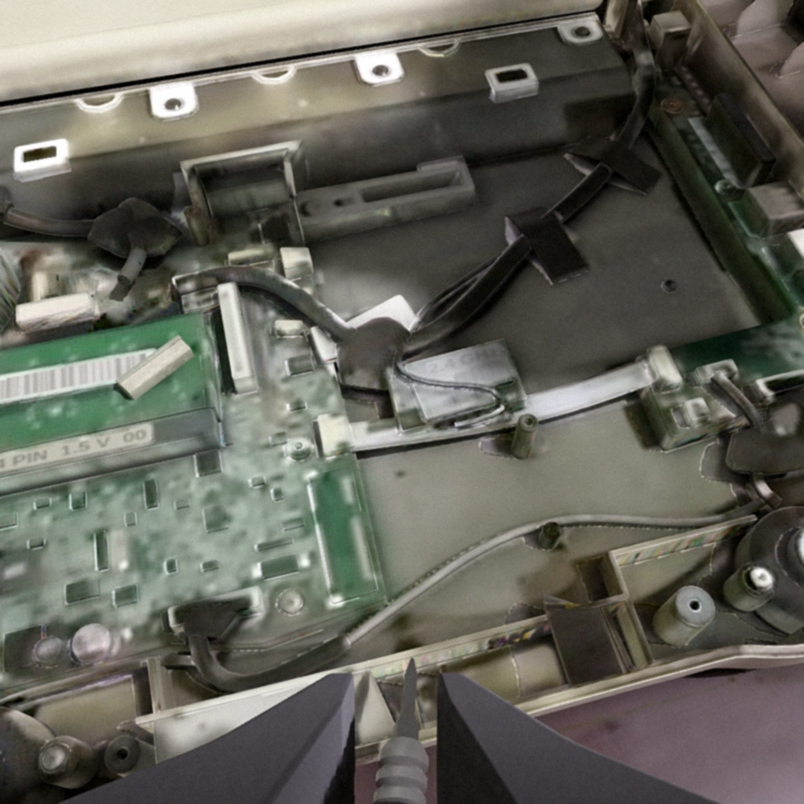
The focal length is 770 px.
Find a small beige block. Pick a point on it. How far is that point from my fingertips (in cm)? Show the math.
Where the fingertips would meet: pixel (395, 727), depth ≈ 8.6 cm
Small beige block: pixel (140, 375), depth ≈ 17.4 cm
Ahead = object depth − fingertip depth = 17.4 − 8.6 = 8.8 cm
Right of the fingertips ≈ -5.9 cm
Down from the fingertips ≈ -4.2 cm
Straight-line distance = √(ahead² + right² + down²) = √(8.8² + (-5.9)² + (-4.2)²) = 11.4 cm
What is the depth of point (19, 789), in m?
0.13
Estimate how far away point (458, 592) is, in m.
0.16
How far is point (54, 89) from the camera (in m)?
0.21
